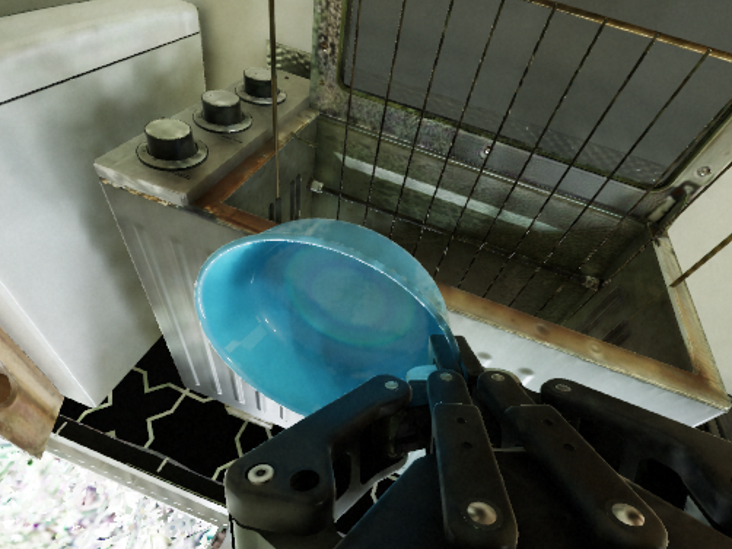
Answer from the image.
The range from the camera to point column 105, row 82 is 0.33 meters.
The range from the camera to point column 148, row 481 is 0.56 meters.
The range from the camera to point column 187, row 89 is 0.42 meters.
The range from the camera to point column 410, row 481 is 0.08 meters.
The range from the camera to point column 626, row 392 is 0.23 meters.
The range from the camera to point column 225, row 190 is 0.27 meters.
